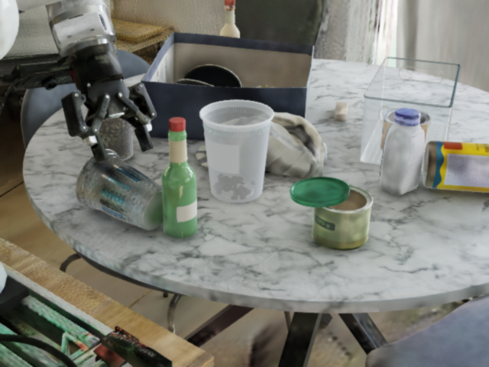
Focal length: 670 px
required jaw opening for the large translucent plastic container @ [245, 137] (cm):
9.4
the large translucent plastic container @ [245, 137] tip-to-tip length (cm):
16.8
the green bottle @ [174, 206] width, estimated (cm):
4.8
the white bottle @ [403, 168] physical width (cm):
6.6
